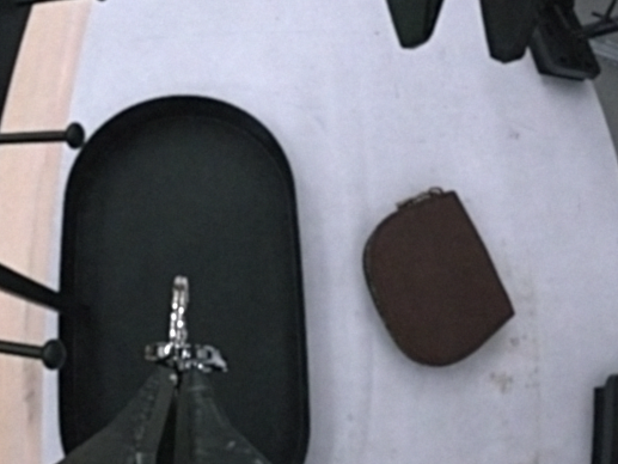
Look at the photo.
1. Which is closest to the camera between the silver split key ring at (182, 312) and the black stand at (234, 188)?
The silver split key ring
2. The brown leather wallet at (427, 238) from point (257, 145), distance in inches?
Approx. 5 inches
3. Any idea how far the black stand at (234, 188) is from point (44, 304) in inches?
Approx. 6 inches
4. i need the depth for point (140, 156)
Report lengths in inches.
Approx. 12 inches
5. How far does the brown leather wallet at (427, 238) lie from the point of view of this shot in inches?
Approx. 12 inches
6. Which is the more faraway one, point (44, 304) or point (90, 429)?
Point (90, 429)
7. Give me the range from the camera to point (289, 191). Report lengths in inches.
Approx. 12 inches
